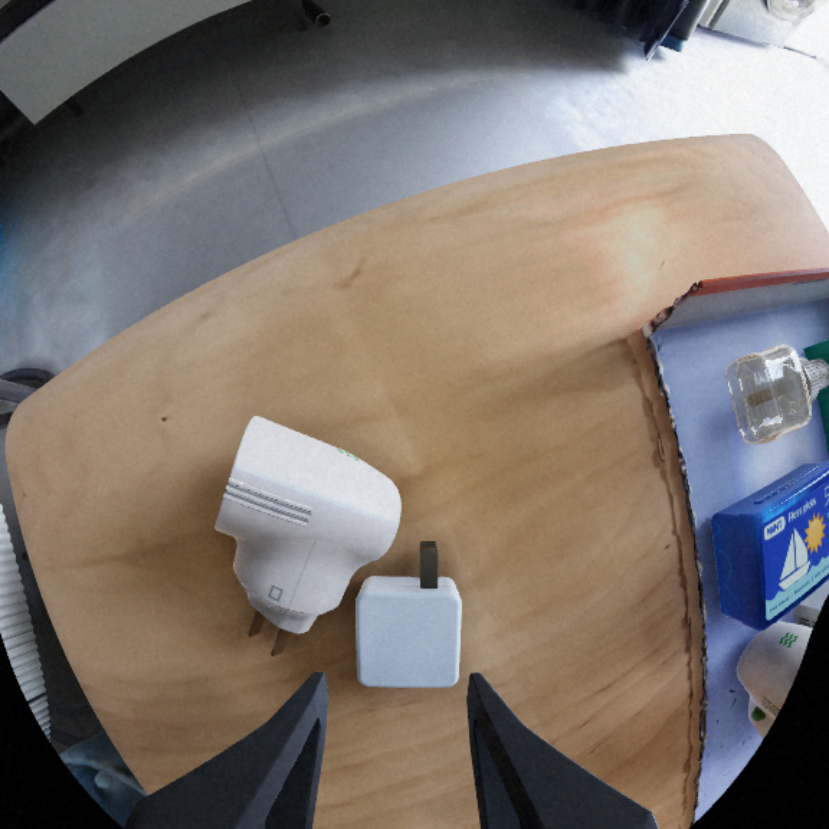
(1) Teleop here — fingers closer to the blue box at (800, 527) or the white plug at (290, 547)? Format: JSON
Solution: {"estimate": "white plug"}
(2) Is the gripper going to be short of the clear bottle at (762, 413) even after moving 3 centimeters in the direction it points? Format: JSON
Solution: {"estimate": true}
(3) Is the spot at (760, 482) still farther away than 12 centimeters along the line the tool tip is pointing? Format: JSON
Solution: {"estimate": false}
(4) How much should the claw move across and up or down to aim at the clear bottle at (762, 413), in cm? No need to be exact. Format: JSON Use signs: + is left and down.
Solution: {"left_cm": -16, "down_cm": -8}
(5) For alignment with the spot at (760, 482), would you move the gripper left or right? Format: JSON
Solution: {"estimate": "right"}
